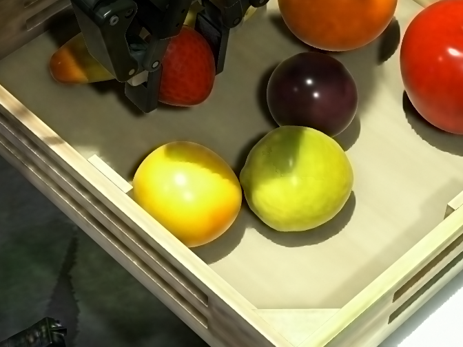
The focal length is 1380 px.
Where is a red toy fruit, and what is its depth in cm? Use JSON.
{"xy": [440, 65], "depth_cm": 75.6}
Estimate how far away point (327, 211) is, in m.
0.74
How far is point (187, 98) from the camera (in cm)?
76.6
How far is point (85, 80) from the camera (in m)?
0.82
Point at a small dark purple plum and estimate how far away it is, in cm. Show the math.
Position in the image: (297, 89)
Endpoints: (268, 82), (358, 102)
Apparent size = √((358 − 268)² + (102 − 82)²) = 92 px
Actual size ≈ 5.2 cm
Depth = focal length × actual size ÷ apparent size = 1380 × 5.2 ÷ 92 = 78.0 cm
